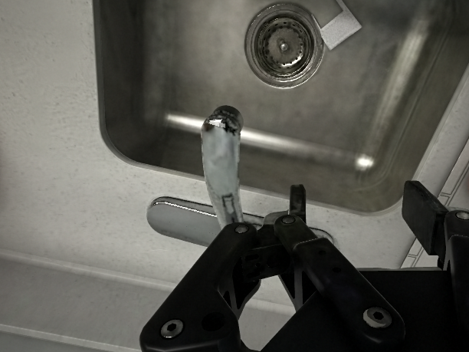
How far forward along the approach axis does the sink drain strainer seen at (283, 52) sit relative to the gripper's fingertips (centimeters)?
35.9 cm

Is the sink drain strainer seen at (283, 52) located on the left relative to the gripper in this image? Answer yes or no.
Yes

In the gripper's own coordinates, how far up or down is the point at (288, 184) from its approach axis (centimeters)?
10.1 cm down

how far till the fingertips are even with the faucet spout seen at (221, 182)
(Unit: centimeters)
4.2 cm

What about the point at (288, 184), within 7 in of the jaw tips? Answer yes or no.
No

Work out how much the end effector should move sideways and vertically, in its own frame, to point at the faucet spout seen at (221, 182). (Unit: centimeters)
8.2 cm to the left / 1.2 cm down

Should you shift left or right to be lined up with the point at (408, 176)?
Right

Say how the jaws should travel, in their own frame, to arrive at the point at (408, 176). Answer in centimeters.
11.9 cm to the right / 7.3 cm down / 21.9 cm forward

